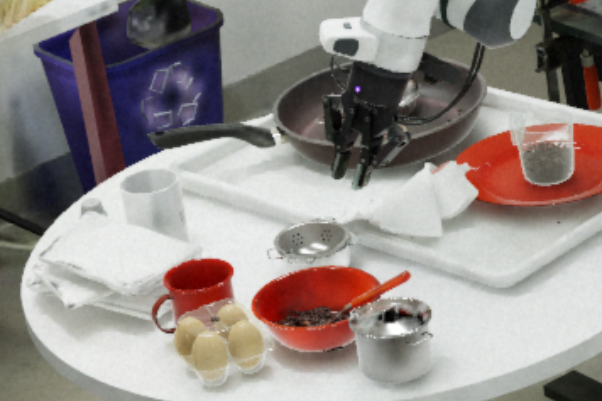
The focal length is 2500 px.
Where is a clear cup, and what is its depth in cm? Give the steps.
Location: (553, 131)
Edge pixels: (517, 145), (573, 145)
Size in the image = 573 - 517 = 56 px
Actual size ≈ 7.5 cm
Distance = focal length · actual size / size in the image = 2500 · 7.5 / 56 = 334.8 cm
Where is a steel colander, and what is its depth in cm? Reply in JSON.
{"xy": [310, 242], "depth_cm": 331.6}
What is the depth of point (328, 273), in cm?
316.1
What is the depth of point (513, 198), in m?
3.373
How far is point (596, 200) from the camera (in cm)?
334.2
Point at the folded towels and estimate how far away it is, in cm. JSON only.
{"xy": [95, 247], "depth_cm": 326.6}
